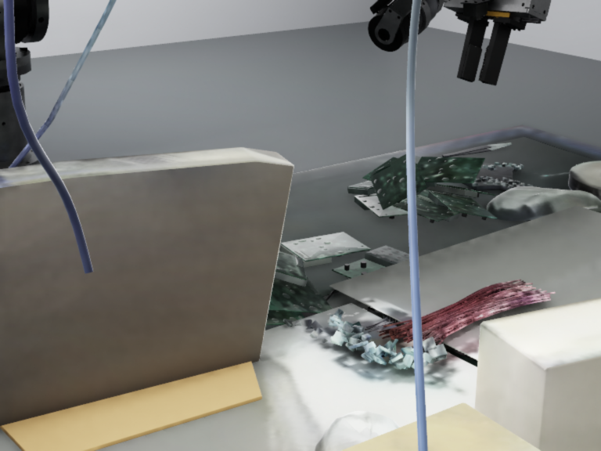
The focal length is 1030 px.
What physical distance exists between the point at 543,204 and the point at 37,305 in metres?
0.708

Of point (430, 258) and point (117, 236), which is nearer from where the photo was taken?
point (117, 236)

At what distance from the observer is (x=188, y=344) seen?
30.55 inches

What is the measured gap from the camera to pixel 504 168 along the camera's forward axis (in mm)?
1382

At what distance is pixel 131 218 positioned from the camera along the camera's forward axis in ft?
2.222

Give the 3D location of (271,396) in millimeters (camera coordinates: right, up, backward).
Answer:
(-22, -129, -778)

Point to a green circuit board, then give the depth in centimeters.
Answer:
(453, 171), 120.5 centimeters

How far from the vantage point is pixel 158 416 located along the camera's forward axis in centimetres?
74.1

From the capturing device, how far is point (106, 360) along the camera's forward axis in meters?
0.741

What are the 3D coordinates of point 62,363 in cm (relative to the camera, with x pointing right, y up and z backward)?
(-16.6, -9.7, -72.2)

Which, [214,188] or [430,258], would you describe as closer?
[214,188]

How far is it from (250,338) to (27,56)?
76.4 cm

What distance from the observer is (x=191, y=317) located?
0.761 metres

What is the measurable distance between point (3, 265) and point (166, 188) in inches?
4.49

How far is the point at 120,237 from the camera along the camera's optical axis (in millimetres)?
682

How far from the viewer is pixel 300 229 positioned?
1.164 meters

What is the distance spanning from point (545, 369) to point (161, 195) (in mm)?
271

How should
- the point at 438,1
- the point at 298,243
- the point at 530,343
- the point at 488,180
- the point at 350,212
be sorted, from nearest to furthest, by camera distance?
the point at 530,343 → the point at 298,243 → the point at 350,212 → the point at 488,180 → the point at 438,1
